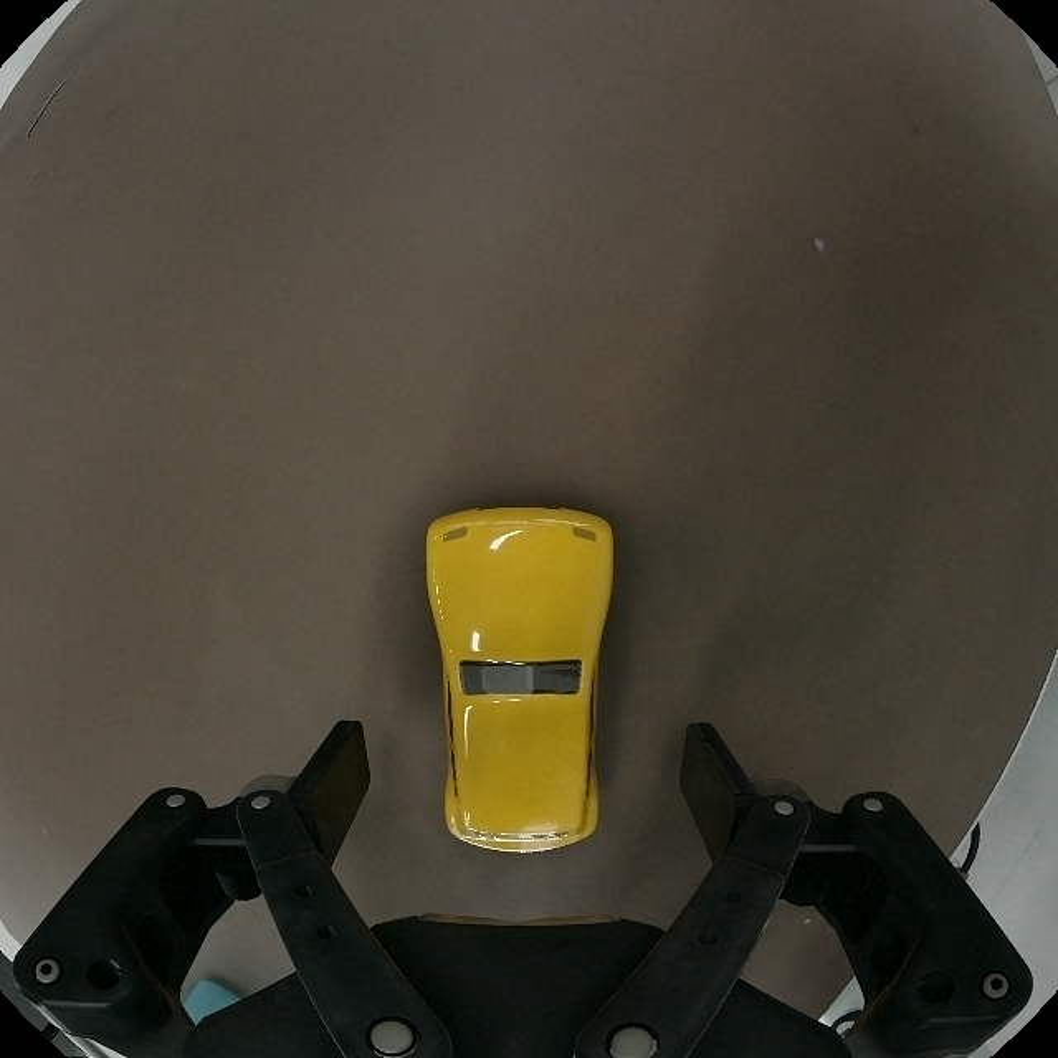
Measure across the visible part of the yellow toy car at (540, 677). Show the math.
Physical span ~ 3.8 cm
Endpoints: (443, 677), (598, 677)
Span in the image = 598 - 443 = 155 px
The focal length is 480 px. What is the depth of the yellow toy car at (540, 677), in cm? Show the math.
Depth = focal length * physical span / span in the image = 480 * 3.8 / 155 = 11.8 cm
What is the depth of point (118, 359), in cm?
12.5
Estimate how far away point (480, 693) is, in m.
0.11
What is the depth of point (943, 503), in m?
0.14
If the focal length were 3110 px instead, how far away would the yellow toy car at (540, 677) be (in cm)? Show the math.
Depth = focal length * physical span / span in the image = 3110 * 3.8 / 155 = 76.2 cm
